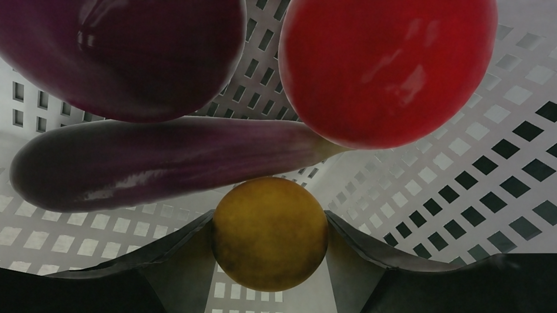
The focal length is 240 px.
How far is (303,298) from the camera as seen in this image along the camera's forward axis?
0.167m

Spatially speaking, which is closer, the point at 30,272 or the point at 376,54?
the point at 376,54

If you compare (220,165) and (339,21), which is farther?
(220,165)

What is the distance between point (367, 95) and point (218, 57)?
1.86 inches

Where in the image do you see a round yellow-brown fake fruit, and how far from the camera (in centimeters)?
[271, 244], 10.0 centimeters

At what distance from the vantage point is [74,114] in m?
0.128

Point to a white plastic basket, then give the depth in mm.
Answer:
(535,18), 108 mm

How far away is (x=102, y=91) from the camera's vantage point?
66 mm

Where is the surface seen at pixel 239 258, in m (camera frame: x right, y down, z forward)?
(-0.017, 0.044, 0.103)

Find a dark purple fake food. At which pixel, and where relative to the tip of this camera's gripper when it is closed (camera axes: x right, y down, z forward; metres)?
[142,159], offset (-0.054, -0.029, -0.032)

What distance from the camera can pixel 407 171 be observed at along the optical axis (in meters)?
0.140

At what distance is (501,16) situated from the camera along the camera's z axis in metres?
0.117

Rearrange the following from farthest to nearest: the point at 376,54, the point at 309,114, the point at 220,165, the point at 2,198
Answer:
the point at 2,198 → the point at 220,165 → the point at 309,114 → the point at 376,54

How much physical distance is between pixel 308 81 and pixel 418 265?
61 millimetres

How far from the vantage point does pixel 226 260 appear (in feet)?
0.352

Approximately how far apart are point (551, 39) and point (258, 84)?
133mm

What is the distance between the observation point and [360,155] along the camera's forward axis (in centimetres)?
16.7

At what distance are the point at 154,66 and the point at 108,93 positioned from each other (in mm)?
16

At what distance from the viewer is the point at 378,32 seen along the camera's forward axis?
0.062 m

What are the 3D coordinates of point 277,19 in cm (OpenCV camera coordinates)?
(0.0, -6.9, 11.9)
